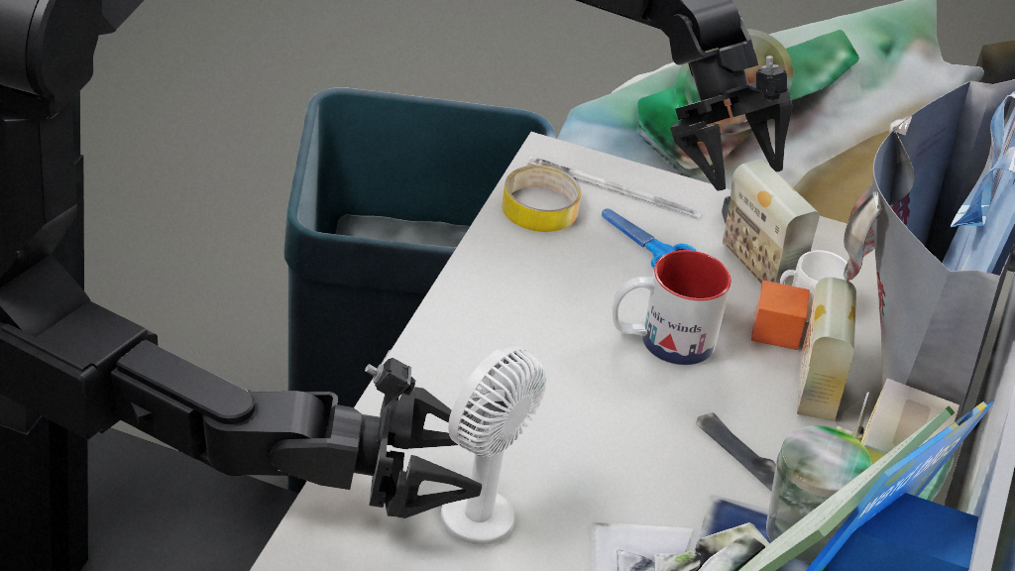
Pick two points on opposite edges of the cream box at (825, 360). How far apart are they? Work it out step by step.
True span ≈ 14.8 cm
Endpoints: (813, 417), (843, 279)
Span in the image = √((843 − 813)² + (417 − 279)²) = 141 px
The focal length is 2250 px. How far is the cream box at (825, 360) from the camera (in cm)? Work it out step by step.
Depth = focal length × true span / span in the image = 2250 × 14.8 / 141 = 236.2 cm
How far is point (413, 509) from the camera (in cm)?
212.3
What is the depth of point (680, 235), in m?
2.593
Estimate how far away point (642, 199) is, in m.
2.633
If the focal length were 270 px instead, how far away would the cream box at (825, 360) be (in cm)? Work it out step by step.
Depth = focal length × true span / span in the image = 270 × 14.8 / 141 = 28.3 cm
